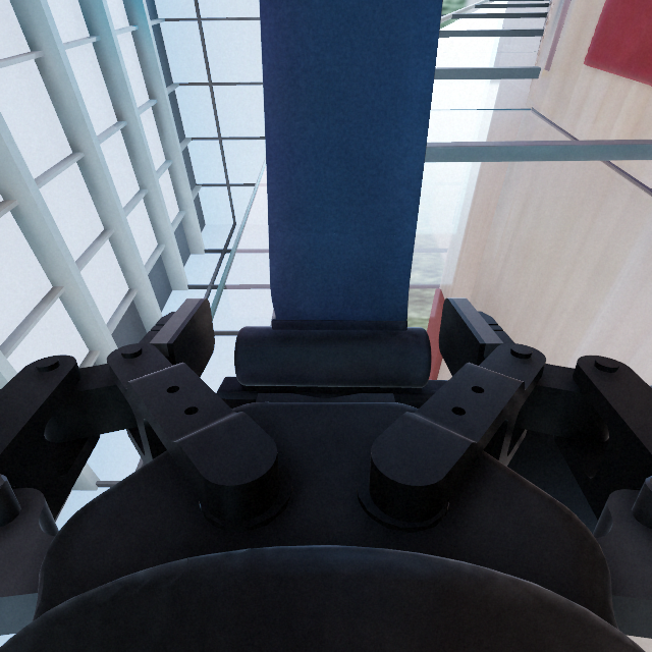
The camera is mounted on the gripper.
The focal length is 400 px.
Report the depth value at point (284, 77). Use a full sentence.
The z-distance from the camera to point (284, 77) is 0.110 m.
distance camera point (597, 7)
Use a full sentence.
In this image, the depth of point (597, 7) is roughly 1.290 m.
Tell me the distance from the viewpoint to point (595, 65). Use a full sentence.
Point (595, 65) sits 1.296 m from the camera.
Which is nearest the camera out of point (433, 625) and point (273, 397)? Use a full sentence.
Comparing point (433, 625) and point (273, 397), the smaller distance from the camera belongs to point (433, 625).
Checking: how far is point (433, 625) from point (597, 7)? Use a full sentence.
As the crow flies, point (433, 625) to point (597, 7) is 1.857 m.
